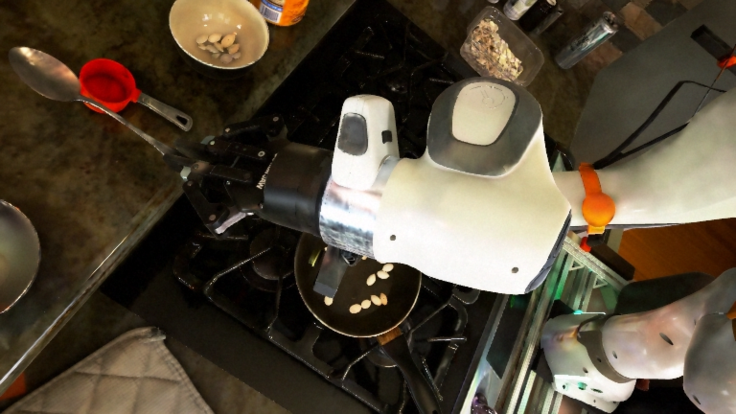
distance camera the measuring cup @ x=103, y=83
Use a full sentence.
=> The measuring cup @ x=103, y=83 is at a depth of 502 mm.
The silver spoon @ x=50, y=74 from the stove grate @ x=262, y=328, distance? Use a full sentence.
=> The actual distance between the silver spoon @ x=50, y=74 and the stove grate @ x=262, y=328 is close to 389 mm.
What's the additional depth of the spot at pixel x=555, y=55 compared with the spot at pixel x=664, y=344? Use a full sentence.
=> Subtracting the depth of the spot at pixel x=664, y=344 from that of the spot at pixel x=555, y=55 gives 416 mm.
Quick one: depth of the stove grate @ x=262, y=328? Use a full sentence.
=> By my estimate, the stove grate @ x=262, y=328 is 612 mm from the camera.
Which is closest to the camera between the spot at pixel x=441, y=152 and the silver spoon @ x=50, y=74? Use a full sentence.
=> Between the spot at pixel x=441, y=152 and the silver spoon @ x=50, y=74, the lens is nearest to the spot at pixel x=441, y=152.
